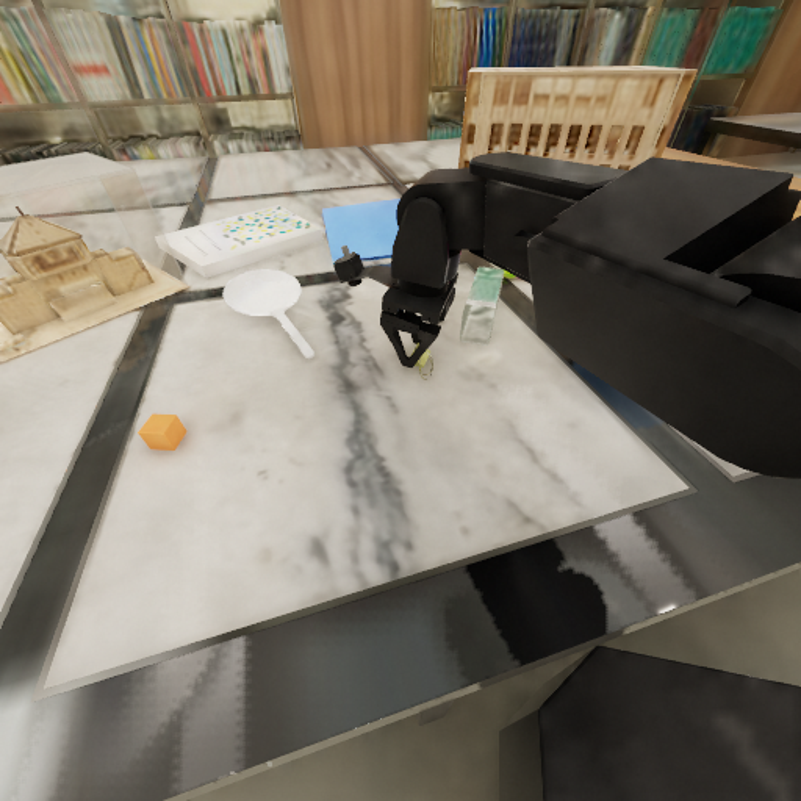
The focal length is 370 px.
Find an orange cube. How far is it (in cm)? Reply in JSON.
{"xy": [160, 437], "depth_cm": 37.1}
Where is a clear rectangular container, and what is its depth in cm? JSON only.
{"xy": [474, 321], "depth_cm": 49.0}
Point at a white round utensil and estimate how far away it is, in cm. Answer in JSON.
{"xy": [251, 298], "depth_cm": 59.8}
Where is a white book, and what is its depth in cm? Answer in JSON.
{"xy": [226, 252], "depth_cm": 70.1}
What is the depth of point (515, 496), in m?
0.34
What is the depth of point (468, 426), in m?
0.41
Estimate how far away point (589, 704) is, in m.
0.33
